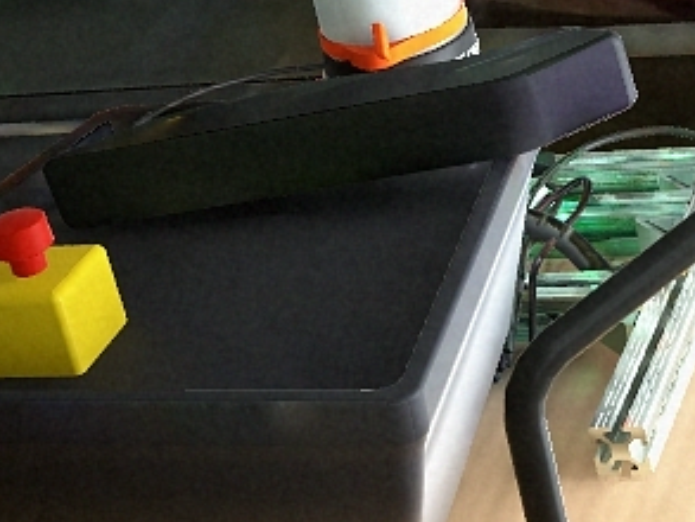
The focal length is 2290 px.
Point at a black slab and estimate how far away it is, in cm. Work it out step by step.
Location: (342, 117)
Edge pixels: (49, 192), (630, 74)
Size in pixels = √((630 - 49)² + (192 - 74)²) = 593 px
Real size ≈ 40.6 cm
Depth = focal length · real size / size in pixels = 2290 · 40.6 / 593 = 156.8 cm
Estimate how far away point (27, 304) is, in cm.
136.3
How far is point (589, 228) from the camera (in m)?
1.769
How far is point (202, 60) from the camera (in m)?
2.323
